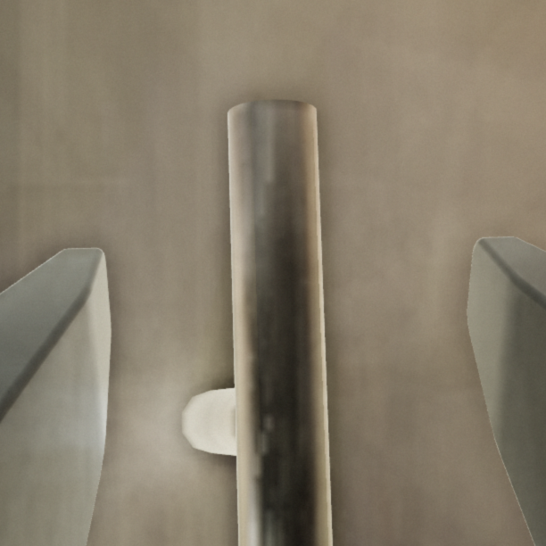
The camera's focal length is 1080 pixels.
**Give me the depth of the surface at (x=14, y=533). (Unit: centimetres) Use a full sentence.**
Along the camera's viewing axis, the surface at (x=14, y=533) is 7.6 cm out.

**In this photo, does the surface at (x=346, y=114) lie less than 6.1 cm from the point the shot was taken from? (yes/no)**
no

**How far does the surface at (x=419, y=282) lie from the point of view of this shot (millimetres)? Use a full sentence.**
The z-distance from the camera to the surface at (x=419, y=282) is 152 mm.

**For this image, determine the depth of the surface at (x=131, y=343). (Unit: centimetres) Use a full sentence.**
Looking through the camera, the surface at (x=131, y=343) is about 13.8 cm away.

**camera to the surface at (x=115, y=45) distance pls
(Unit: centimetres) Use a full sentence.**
The surface at (x=115, y=45) lies at roughly 14.3 cm from the camera.

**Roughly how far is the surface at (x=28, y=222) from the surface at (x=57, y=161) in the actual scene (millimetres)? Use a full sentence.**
As the crow flies, the surface at (x=28, y=222) to the surface at (x=57, y=161) is 9 mm.

